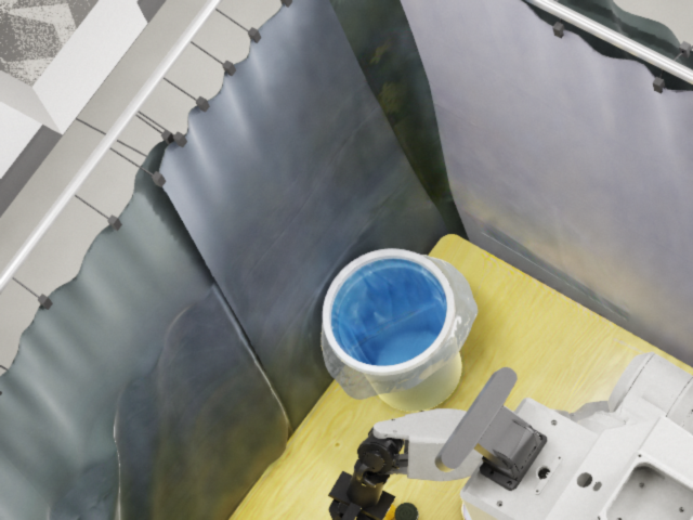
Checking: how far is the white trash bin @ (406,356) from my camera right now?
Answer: 15.1 feet, roughly.
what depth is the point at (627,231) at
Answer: Looks like 13.8 feet.
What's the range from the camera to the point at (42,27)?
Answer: The point at (42,27) sits about 8.2 feet away.
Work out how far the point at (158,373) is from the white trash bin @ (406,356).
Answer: Roughly 2.3 feet.
